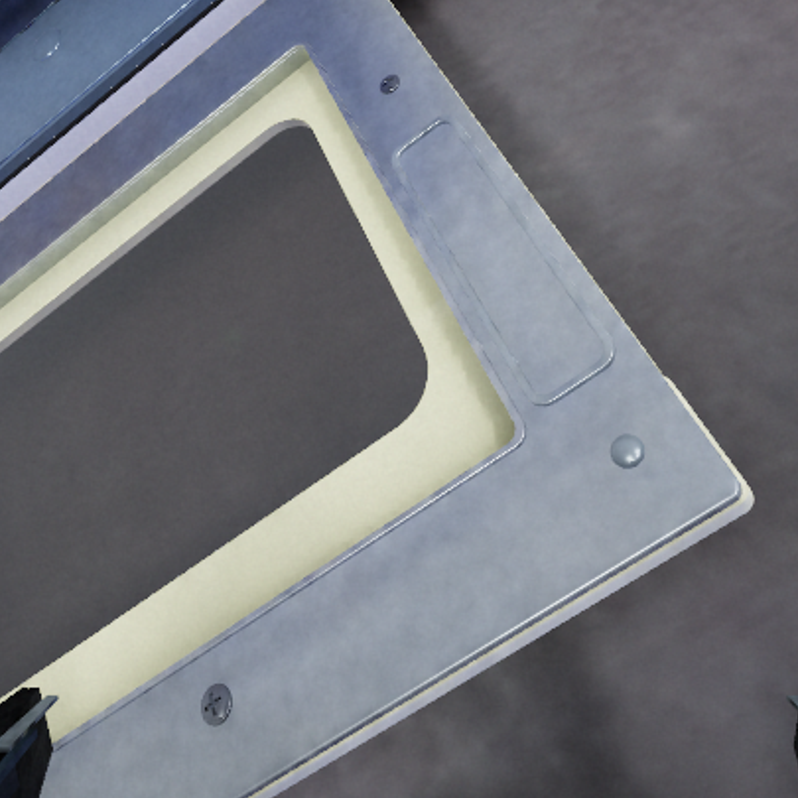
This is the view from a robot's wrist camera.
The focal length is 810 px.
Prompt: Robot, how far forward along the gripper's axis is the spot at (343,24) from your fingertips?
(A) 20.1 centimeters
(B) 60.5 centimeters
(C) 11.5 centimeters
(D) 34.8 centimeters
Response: C

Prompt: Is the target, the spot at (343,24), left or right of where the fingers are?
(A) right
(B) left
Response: B

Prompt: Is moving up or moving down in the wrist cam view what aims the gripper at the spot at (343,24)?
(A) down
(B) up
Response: B

